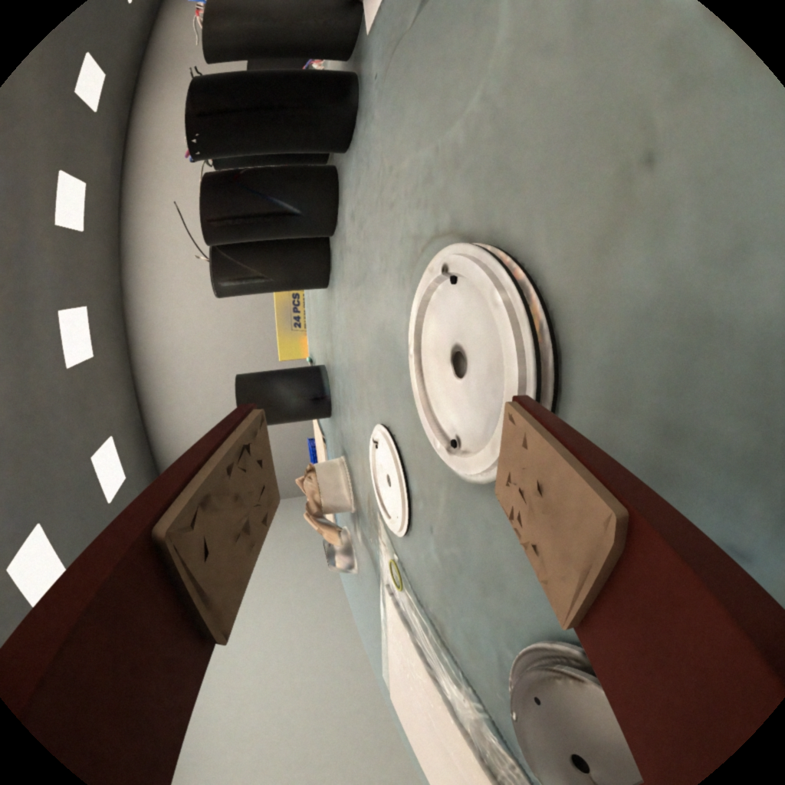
fingertip offset to the beige cloth at pixel 310,480 (cm) ... left: 10, down: 22, forward: 33
the off-white short cylinder at pixel 341,487 vertical displacement from TCP boresight, wrist camera (cm) ... down: 23
Vertical gripper aim correction toward the flat white rectangular sheet at pixel 440,741 (wrist cam) ... down
Hand cam up/down from the gripper's centerline for the point at 587,300 ... up
the point at 587,300 left-right relation to gripper ... right
the off-white short cylinder at pixel 341,487 lateral position vs fingertips (cm) ... left: 6
